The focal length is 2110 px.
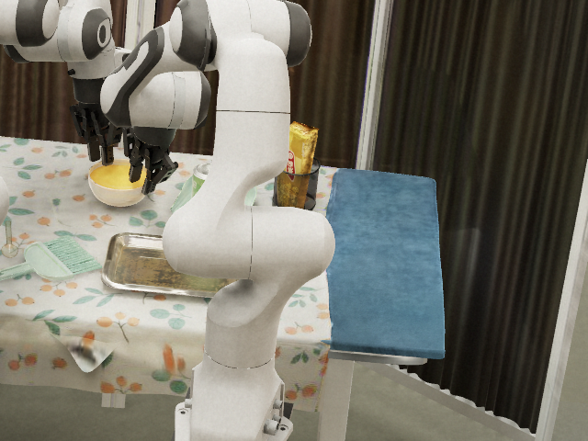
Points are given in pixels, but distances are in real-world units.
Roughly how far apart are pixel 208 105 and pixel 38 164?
20.71 inches

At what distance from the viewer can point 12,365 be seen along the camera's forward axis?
3588 millimetres

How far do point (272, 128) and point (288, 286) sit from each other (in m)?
0.24

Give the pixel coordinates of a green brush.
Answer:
(41, 265)

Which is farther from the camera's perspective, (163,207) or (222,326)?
(163,207)

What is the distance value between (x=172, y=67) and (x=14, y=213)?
0.57 metres

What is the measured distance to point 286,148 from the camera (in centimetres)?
312.5

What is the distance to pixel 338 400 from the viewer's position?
394.0 cm

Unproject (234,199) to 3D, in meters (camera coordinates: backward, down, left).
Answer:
(-3.093, -0.030, 0.087)

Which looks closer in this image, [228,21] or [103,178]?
[228,21]

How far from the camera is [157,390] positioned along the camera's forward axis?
3.62 m

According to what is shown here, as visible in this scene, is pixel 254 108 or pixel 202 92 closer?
pixel 254 108

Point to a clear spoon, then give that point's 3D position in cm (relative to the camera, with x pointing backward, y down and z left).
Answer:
[7, 252], at (-369.6, 5.6, 50.2)

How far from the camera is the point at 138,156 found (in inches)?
148.74

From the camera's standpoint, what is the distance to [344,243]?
382.0 cm

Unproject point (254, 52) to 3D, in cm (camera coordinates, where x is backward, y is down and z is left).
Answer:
(-309.7, -24.6, 5.9)

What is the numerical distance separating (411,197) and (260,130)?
928mm

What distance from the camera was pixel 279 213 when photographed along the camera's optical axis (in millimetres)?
3124

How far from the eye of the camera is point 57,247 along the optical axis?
3715 millimetres
